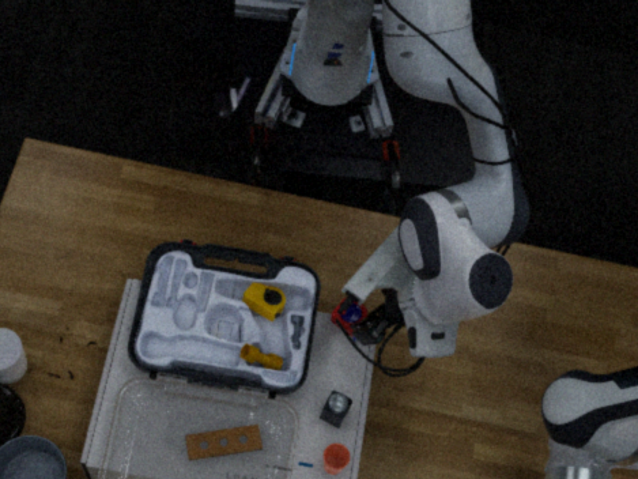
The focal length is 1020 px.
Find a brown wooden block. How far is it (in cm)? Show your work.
Pixel: (197, 438)
Edges: (186, 448), (260, 436)
Size in pixels = √((260 − 186)² + (448 − 436)²) = 75 px
True size ≈ 11.5 cm
Depth = focal length × true size / size in pixels = 1020 × 11.5 / 75 = 156.4 cm
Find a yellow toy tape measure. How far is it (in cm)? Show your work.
Pixel: (264, 297)
Edges: (247, 288), (282, 309)
Size in pixels = √((282 − 247)² + (309 − 288)²) = 41 px
True size ≈ 6.6 cm
Depth = focal length × true size / size in pixels = 1020 × 6.6 / 41 = 164.2 cm
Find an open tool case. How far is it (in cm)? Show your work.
Pixel: (202, 340)
Edges: (125, 380), (297, 409)
Size in pixels = √((297 − 125)² + (409 − 380)²) = 174 px
True size ≈ 27.0 cm
Depth = focal length × true size / size in pixels = 1020 × 27.0 / 174 = 158.3 cm
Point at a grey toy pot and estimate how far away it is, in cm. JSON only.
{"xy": [14, 471], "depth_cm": 165.9}
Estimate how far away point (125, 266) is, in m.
1.816
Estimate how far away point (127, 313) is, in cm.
165.4
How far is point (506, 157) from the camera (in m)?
1.346
